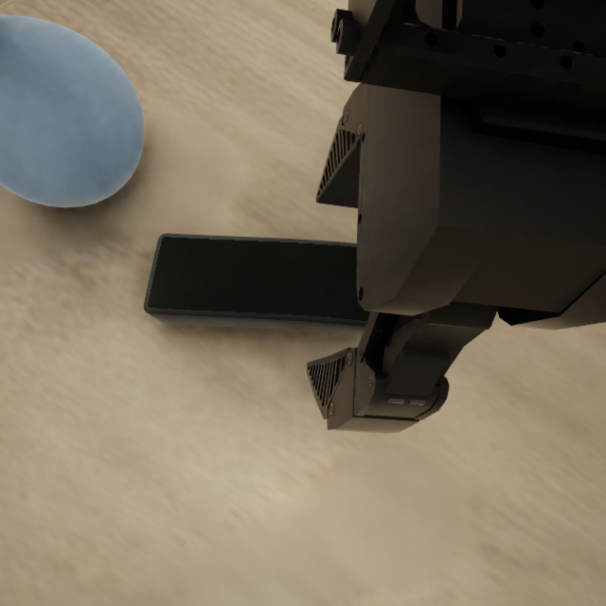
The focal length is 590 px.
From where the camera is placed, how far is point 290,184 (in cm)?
33.9

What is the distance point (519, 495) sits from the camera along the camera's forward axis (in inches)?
11.77

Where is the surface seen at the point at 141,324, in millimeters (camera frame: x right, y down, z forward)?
(-89, 12, 326)

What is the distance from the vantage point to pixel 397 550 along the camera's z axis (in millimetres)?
297

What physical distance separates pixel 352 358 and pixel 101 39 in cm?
27.8

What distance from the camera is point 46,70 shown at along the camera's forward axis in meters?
0.249

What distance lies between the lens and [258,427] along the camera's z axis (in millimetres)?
312

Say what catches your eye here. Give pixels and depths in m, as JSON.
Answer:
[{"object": "black rectangular block", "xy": [271, 270], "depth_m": 0.294}]

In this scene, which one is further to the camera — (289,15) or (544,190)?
(289,15)

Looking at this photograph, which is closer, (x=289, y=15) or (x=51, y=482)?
(x=51, y=482)

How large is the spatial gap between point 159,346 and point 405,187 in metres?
0.224

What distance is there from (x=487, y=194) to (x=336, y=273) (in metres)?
0.181

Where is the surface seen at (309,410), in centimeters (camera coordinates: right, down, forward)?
(0.3, 5.7, 31.3)

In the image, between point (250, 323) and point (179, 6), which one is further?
point (179, 6)

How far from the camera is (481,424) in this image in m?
0.307

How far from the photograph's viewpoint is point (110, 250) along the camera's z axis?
13.23 inches

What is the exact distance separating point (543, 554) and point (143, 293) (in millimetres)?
248

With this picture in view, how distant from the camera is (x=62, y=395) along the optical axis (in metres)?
0.321
